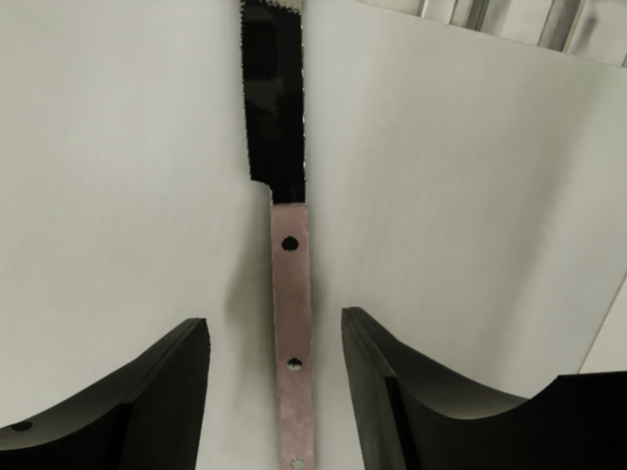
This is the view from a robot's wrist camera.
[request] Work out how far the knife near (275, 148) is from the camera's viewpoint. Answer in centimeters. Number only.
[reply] 14.7
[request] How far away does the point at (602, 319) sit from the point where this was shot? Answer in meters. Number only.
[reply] 0.179
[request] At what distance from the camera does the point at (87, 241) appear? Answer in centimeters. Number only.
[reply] 15.9
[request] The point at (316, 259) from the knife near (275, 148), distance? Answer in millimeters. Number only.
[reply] 41
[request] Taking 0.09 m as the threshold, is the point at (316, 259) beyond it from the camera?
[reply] yes
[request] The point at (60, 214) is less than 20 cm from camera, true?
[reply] yes
